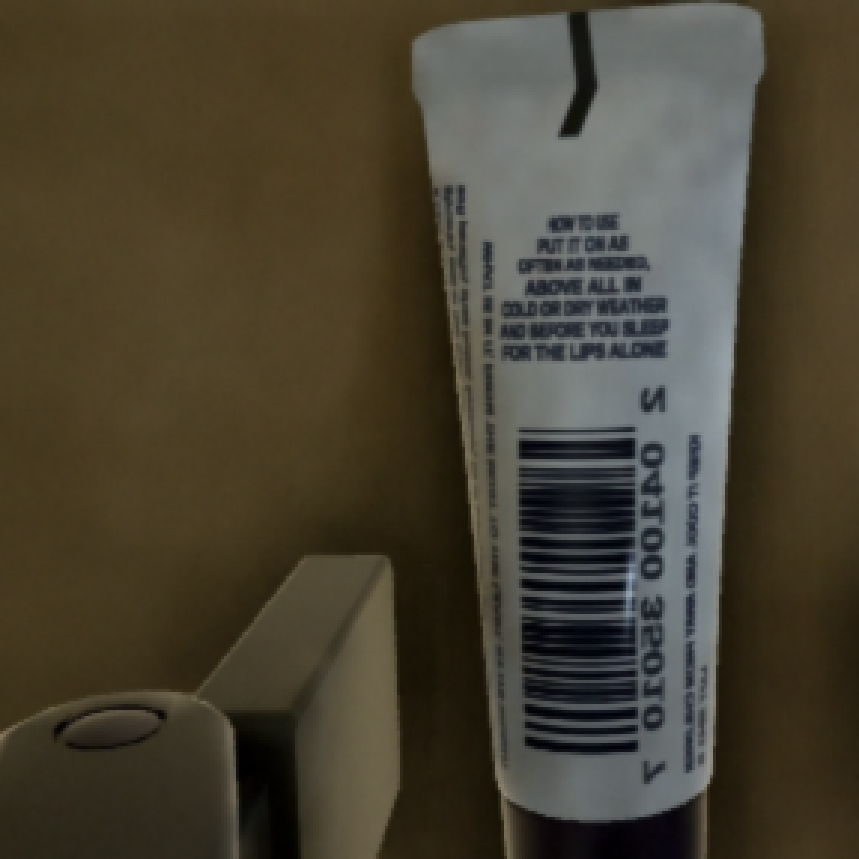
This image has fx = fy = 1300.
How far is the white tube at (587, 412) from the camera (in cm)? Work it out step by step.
Physical size ≈ 6.3 cm
Endpoints: (587, 11), (587, 820)
Size in pixels = 820 - 11 = 809 px
Depth = focal length × physical size / size in pixels = 1300 × 6.3 / 809 = 10.1 cm
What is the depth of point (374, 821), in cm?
10.0
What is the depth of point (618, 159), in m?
0.10
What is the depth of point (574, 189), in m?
0.10
